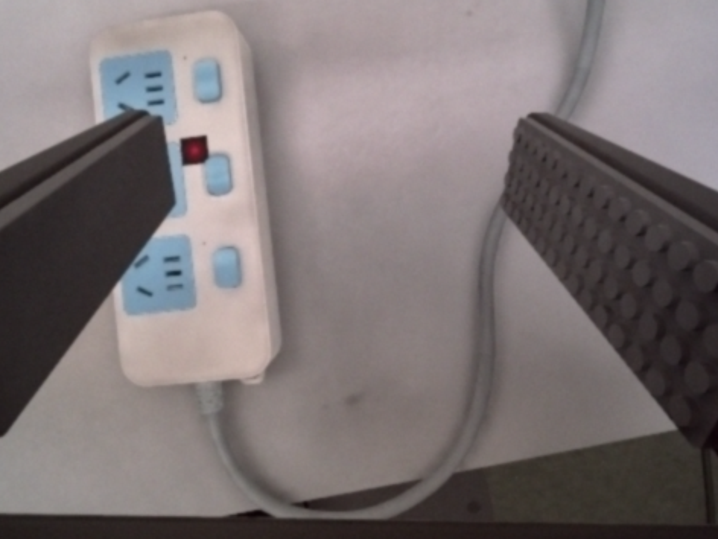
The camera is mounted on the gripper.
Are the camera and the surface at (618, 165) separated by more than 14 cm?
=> no
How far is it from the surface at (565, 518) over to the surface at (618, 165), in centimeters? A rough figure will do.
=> It's about 101 cm.
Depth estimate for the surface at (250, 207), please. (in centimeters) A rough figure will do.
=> Its depth is about 20 cm.
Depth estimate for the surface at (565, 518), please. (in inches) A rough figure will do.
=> It's roughly 35 in from the lens.
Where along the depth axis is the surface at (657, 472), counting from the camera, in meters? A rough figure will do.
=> Somewhere near 0.90 m.
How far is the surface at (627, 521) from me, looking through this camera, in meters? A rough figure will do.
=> Somewhere near 0.90 m.
